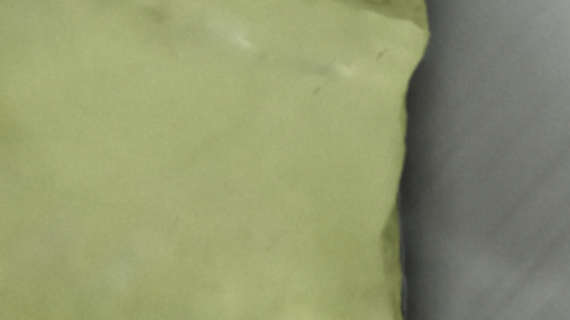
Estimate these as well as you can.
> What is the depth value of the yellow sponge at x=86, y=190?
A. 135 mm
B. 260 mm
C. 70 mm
A.
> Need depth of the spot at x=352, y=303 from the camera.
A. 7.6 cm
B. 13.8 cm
B.
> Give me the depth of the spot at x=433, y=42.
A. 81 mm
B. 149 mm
B.
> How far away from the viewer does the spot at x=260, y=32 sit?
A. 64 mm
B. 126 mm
B.
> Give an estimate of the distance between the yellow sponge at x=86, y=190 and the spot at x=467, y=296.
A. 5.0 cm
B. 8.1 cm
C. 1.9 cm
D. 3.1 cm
A.
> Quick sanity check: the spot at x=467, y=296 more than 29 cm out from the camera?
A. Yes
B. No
B.
